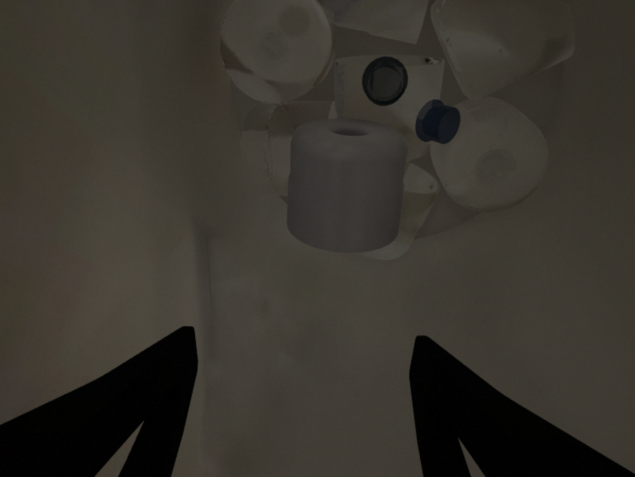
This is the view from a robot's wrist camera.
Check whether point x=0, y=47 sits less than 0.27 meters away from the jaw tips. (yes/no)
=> Yes.
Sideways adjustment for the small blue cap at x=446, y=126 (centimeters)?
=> 7.3 centimeters right.
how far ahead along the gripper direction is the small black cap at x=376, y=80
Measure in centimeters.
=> 13.9 centimeters.
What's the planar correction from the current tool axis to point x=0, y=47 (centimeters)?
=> 8.0 centimeters left / 7.2 centimeters up.
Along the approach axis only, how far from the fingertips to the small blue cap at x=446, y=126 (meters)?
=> 0.149 meters.
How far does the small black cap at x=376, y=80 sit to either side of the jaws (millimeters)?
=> 32 millimeters right.
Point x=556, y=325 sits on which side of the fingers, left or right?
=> Right.
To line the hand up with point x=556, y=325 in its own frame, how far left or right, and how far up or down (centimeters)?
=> 10.7 centimeters right / 3.9 centimeters down.
